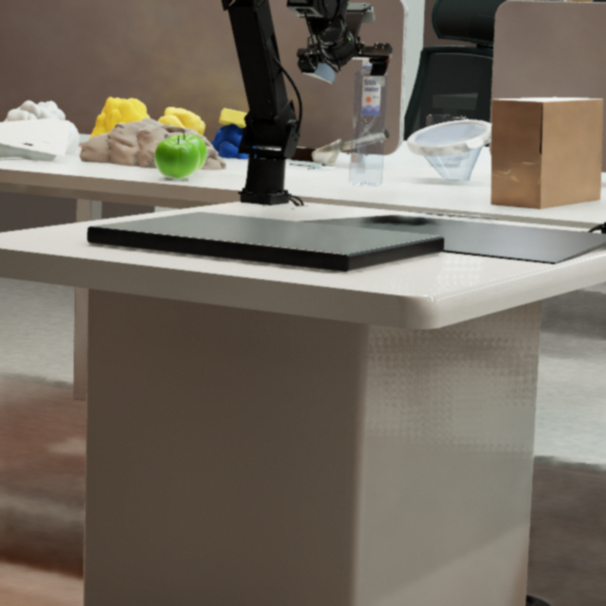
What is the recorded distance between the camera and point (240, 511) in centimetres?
236.3

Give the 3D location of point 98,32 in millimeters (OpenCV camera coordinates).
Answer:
(-451, -595, 4180)

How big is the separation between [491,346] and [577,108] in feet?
2.38

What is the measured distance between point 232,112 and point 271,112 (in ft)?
2.96

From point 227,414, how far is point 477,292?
0.38 meters

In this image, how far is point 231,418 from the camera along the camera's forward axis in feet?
7.72

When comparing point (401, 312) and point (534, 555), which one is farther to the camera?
point (534, 555)

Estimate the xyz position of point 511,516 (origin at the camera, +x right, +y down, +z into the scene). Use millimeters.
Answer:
(295, 302, 2689)

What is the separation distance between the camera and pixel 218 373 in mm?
2355

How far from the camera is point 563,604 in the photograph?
3.48m

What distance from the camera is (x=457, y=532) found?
2536 millimetres

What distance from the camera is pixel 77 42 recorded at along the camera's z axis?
4211 millimetres

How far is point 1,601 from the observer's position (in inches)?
133.39

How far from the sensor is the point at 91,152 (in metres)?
3.67

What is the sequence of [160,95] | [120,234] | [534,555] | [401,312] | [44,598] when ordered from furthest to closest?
[160,95]
[534,555]
[44,598]
[120,234]
[401,312]

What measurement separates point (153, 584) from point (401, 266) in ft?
1.74

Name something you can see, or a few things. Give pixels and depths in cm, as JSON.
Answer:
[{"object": "brown box", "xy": [536, 160], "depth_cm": 306.1}, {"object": "round food container", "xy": [436, 144], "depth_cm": 349.2}, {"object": "black flat slab", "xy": [162, 231], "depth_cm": 238.0}, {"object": "metal handled utensil", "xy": [327, 157], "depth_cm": 378.7}, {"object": "green apple", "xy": [177, 159], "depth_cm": 334.6}]

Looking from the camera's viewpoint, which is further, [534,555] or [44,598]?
[534,555]
